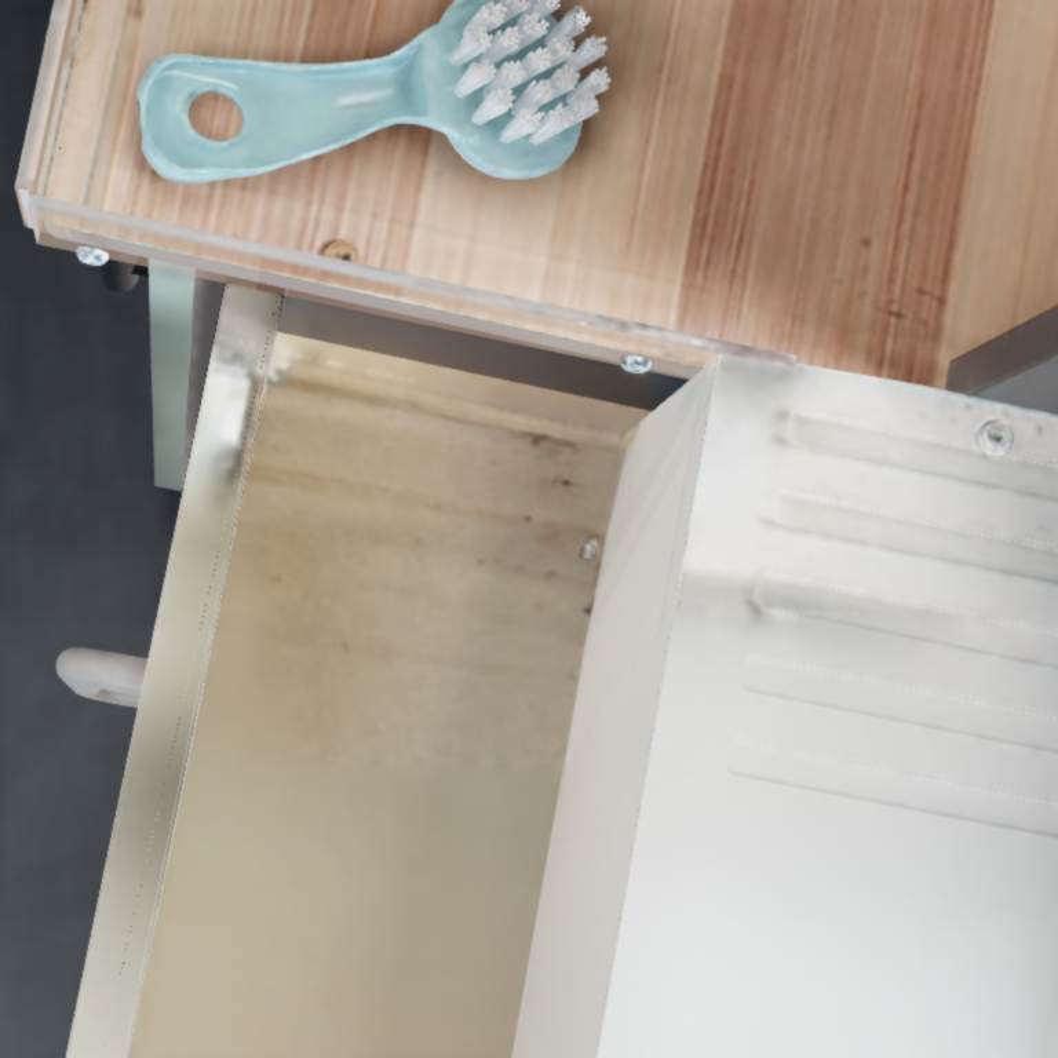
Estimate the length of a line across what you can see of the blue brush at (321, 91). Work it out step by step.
Actual size ≈ 9.9 cm
Edge pixels: (136, 95), (608, 87)
Apparent size = sqrt((608 - 136)^2 + (95 - 87)^2) = 472 px
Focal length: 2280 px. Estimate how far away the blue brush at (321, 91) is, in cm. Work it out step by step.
Depth = focal length * actual size / apparent size = 2280 * 9.9 / 472 = 47.8 cm
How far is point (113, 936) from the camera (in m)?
0.536
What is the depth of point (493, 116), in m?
0.468
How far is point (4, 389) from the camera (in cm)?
98.1
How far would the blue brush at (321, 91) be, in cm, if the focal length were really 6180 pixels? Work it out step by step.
Depth = focal length * actual size / apparent size = 6180 * 9.9 / 472 = 129.6 cm
